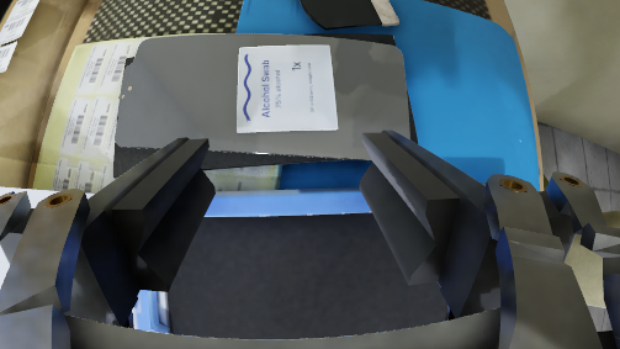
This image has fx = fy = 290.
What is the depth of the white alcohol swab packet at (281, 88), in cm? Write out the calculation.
Real span ≈ 5.1 cm
Edges: (238, 90), (333, 86)
Span in pixels = √((333 − 238)² + (90 − 86)²) = 95 px
Distance from the camera = focal length × real span / span in pixels = 290 × 5.1 / 95 = 15.6 cm
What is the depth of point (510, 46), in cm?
16.4
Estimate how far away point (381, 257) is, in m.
0.14
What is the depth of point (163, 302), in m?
0.13
